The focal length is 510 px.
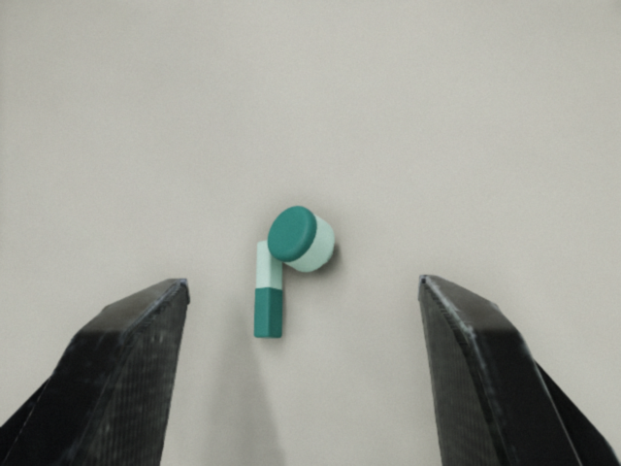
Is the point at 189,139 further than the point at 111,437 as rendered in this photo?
Yes

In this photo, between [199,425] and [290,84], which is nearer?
[199,425]

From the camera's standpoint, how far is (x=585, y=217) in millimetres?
131

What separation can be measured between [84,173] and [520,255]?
0.381ft

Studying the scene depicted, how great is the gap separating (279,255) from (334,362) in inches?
1.16

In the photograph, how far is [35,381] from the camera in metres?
0.122

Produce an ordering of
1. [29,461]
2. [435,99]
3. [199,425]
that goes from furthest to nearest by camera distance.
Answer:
[435,99]
[199,425]
[29,461]

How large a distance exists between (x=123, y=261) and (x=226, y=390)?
4.2 cm

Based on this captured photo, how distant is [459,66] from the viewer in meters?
0.143

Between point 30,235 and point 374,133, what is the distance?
0.094 meters

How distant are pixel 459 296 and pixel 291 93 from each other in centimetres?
8.2

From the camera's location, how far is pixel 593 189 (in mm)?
133

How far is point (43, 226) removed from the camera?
13.2 centimetres

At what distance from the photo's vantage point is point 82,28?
0.483 feet

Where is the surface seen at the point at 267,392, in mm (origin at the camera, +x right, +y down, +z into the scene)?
(-10, 38, 121)

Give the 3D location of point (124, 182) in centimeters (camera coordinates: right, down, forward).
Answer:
(-4.9, -1.4, 13.5)

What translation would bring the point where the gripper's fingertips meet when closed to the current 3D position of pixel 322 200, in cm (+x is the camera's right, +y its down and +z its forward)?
(0.6, -1.9, 3.4)

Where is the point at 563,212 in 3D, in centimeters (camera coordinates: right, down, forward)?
(6.6, -0.5, 13.2)

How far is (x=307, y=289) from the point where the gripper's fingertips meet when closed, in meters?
0.028

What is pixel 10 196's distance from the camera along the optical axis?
134 mm

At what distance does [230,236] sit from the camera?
0.429ft

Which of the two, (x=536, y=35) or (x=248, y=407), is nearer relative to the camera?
(x=248, y=407)

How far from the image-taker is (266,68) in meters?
0.143

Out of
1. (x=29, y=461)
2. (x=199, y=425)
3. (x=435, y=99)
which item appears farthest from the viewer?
(x=435, y=99)

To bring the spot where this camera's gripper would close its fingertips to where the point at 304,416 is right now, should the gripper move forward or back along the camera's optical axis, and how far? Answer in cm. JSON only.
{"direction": "forward", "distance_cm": 2.0}

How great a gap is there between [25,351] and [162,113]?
0.070 m

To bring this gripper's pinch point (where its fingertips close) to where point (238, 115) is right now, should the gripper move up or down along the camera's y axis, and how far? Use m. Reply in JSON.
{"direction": "up", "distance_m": 0.043}
